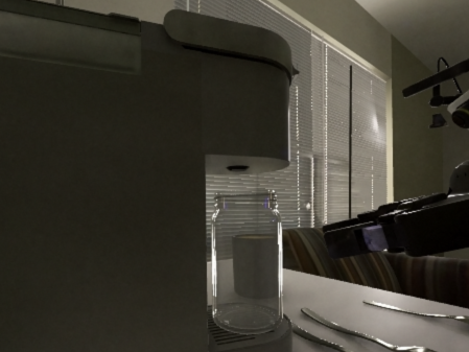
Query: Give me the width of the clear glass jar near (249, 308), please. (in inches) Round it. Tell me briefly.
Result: Measured across, the clear glass jar near (249, 308) comes to 3in.
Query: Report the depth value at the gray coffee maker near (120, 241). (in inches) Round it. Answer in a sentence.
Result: Relative to the camera, the gray coffee maker near (120, 241) sits at a depth of 7in.
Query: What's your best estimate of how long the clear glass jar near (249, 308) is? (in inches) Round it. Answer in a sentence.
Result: In the real world, the longest dimension of the clear glass jar near (249, 308) is about 5in.
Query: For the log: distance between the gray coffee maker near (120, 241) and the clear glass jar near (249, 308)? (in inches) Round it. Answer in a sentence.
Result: The gray coffee maker near (120, 241) and the clear glass jar near (249, 308) are 5in apart.
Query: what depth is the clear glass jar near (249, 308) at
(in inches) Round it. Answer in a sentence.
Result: In this image, the depth of the clear glass jar near (249, 308) is roughly 9in.
